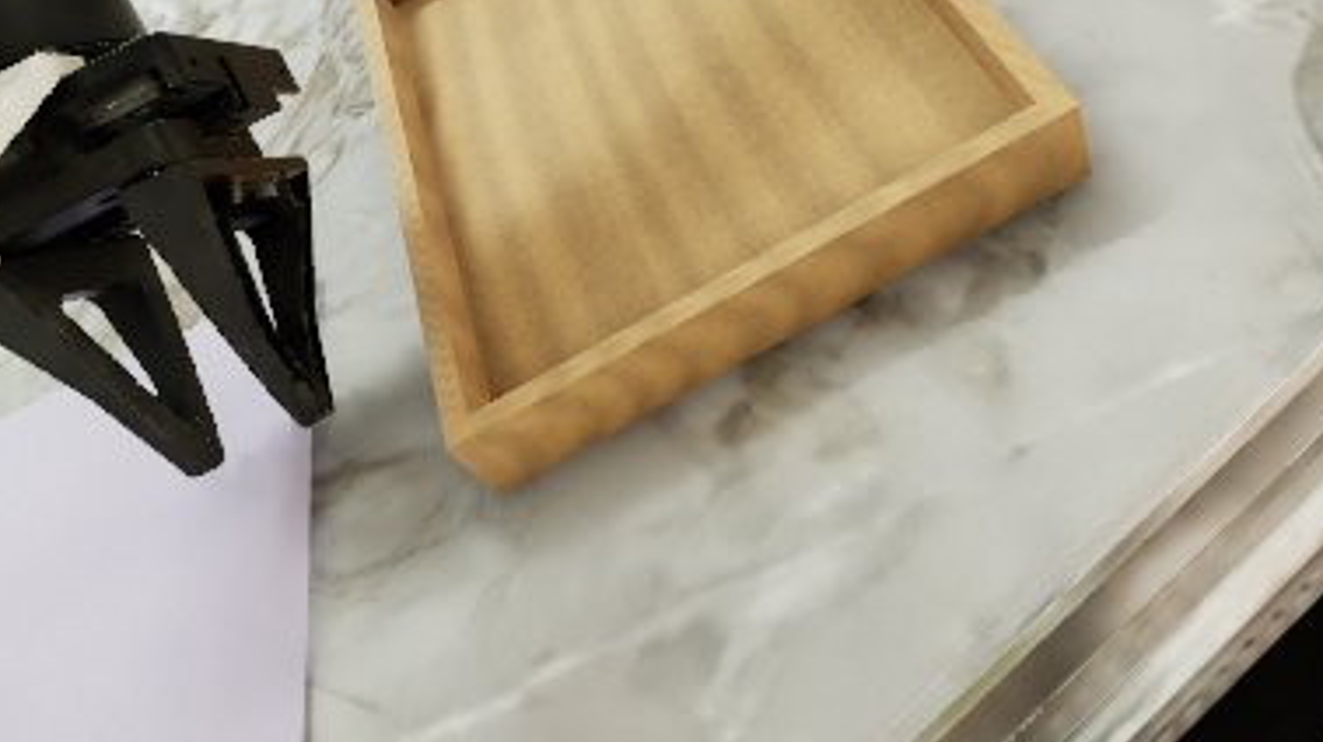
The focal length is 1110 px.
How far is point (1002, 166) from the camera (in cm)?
29.3
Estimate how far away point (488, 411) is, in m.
0.302
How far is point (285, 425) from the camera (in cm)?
36.4
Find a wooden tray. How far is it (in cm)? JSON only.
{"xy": [1020, 166], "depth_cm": 29.5}
